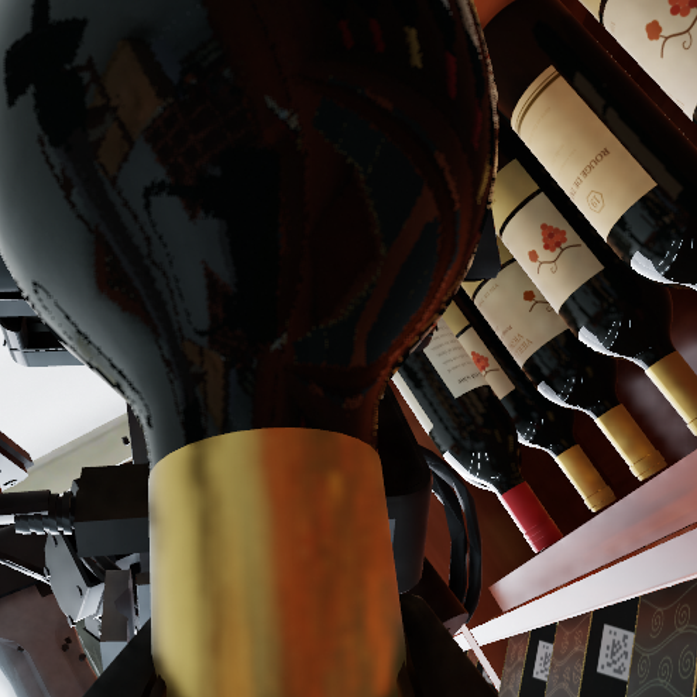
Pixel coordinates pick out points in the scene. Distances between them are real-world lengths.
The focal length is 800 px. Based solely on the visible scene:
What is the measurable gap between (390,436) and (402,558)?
21 millimetres

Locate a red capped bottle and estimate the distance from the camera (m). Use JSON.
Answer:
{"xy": [446, 371], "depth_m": 0.702}

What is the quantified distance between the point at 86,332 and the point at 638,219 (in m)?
0.457

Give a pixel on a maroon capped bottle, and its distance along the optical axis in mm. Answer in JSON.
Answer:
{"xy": [648, 210], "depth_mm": 489}

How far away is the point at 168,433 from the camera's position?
84mm

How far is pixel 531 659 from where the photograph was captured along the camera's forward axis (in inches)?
29.19

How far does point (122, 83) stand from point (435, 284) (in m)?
0.042

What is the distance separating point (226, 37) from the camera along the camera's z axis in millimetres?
80

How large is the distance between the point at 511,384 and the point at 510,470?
116 mm

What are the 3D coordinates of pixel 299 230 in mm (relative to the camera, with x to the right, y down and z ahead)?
(-5, -12, 83)

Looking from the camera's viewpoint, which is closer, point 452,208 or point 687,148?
point 452,208

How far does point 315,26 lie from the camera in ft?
0.270

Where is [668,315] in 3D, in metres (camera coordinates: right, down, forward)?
(0.227, -0.023, 0.586)

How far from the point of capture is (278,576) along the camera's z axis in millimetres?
73

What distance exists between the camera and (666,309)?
584 millimetres

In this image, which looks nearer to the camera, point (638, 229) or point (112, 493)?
point (112, 493)

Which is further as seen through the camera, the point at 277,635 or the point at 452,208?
the point at 452,208

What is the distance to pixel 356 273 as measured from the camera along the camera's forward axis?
0.285ft

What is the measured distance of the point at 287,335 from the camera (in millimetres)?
84
